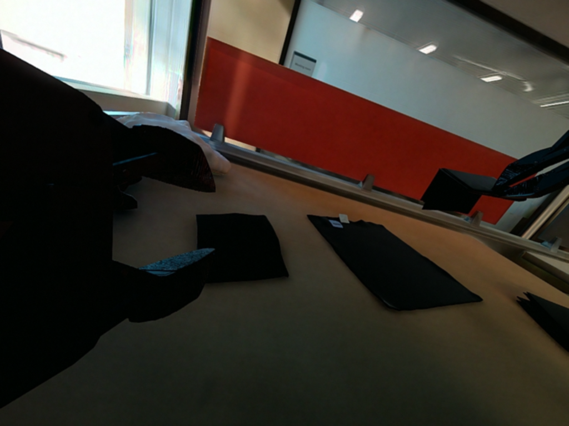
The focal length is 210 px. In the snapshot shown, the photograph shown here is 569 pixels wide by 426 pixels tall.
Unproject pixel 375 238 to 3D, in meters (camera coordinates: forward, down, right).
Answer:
(0.587, 0.071, 0.250)

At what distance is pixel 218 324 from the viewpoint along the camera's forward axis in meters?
0.226

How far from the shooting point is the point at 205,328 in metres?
0.218

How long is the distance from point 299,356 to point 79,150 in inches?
9.67

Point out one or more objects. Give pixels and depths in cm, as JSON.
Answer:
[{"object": "black cloth", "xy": [383, 257], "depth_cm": 49.4}]

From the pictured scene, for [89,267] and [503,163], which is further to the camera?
[503,163]

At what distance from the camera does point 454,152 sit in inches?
36.23

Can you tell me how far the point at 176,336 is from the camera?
203 mm

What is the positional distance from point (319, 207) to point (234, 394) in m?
0.565

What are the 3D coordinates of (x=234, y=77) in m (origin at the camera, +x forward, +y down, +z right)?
(0.773, -0.492, -0.183)

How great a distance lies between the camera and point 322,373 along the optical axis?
215mm

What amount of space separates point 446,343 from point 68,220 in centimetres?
43.3

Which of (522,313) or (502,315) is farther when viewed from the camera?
(522,313)

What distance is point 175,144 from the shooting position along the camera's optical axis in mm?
126

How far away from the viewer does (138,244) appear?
293mm

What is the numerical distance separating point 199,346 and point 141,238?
0.186m

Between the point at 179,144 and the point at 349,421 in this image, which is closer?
the point at 179,144

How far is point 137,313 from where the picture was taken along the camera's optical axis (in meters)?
0.099
